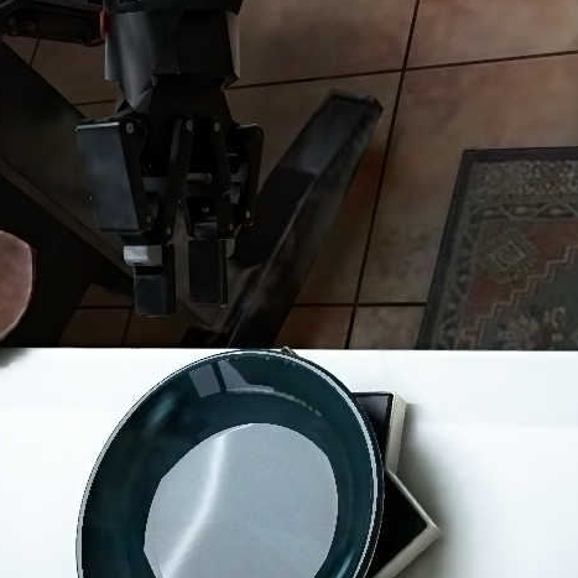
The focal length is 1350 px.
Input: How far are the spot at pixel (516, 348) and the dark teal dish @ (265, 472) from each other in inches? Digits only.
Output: 42.1
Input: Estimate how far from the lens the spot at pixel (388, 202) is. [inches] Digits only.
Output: 68.3
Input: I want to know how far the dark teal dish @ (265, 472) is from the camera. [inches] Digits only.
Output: 20.1
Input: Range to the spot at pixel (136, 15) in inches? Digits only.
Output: 27.2
